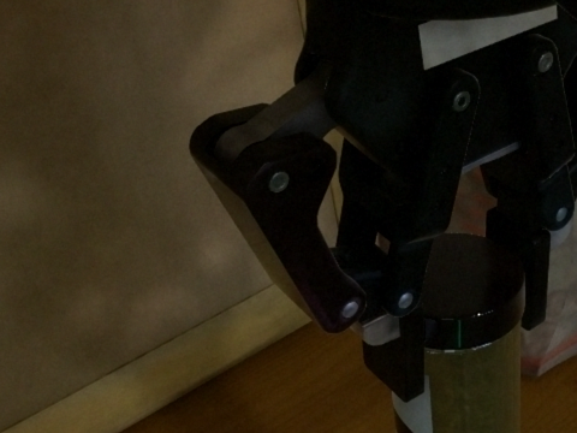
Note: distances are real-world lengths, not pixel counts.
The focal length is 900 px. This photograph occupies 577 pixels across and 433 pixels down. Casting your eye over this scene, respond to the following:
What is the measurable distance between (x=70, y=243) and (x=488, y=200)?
24.5 centimetres

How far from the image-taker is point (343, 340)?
632mm

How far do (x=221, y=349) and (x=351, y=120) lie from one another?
0.430 m

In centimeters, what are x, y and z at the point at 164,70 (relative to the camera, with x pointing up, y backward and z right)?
(8.5, -53.1, -7.2)

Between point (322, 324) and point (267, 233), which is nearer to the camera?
point (267, 233)

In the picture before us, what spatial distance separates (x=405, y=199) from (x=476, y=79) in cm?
3.7

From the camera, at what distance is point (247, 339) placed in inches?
24.54

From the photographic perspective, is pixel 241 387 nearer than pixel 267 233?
No

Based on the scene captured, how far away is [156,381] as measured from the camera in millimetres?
589

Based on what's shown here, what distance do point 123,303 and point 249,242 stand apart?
0.348 m

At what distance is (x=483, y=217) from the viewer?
53.4cm

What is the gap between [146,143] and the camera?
1.766ft

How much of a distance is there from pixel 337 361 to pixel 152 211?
166 millimetres

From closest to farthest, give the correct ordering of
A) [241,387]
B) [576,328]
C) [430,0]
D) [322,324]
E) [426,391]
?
1. [430,0]
2. [322,324]
3. [426,391]
4. [576,328]
5. [241,387]

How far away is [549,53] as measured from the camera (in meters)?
0.215

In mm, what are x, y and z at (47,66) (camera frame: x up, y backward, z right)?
(80, -491, -129)

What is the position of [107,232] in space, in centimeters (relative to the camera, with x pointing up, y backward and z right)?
(-1.0, -54.0, -10.7)

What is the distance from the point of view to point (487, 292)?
10.14 inches

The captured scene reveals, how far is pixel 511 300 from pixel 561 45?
73 millimetres

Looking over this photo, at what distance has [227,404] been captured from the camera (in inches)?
23.34

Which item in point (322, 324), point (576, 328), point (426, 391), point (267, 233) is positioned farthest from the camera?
point (576, 328)

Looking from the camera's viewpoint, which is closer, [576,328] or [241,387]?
[576,328]

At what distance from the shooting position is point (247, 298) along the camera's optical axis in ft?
2.015
